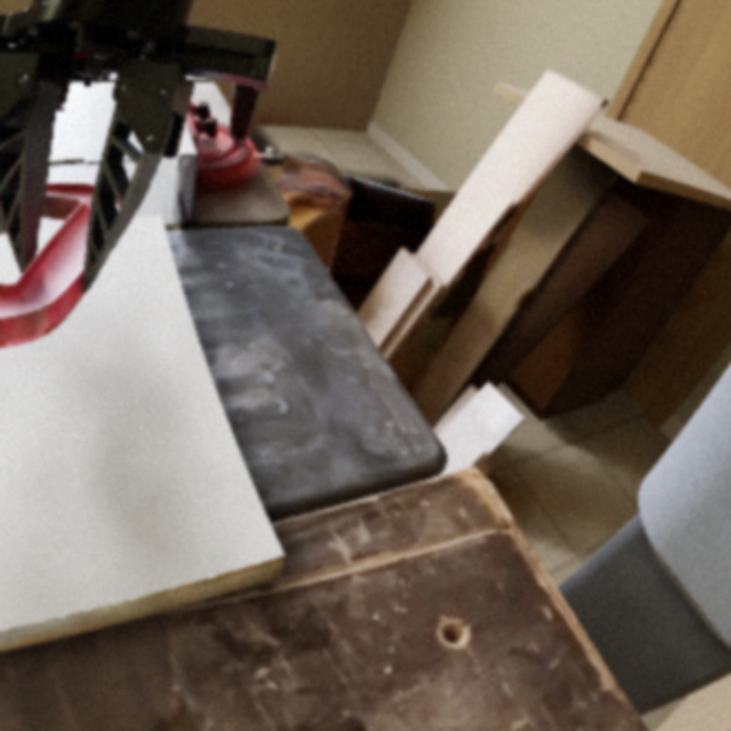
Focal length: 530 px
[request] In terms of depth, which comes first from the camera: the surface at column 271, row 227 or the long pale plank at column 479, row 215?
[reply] The surface at column 271, row 227.
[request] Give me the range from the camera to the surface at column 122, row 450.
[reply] 194 mm.
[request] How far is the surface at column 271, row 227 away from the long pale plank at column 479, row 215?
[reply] 904 mm.
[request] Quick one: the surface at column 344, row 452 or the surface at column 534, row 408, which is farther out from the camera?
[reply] The surface at column 534, row 408.
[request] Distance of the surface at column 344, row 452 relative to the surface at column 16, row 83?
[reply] 212 mm.
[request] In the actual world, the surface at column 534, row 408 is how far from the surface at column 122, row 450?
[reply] 1621 mm.
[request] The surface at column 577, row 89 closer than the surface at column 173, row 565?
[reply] No.
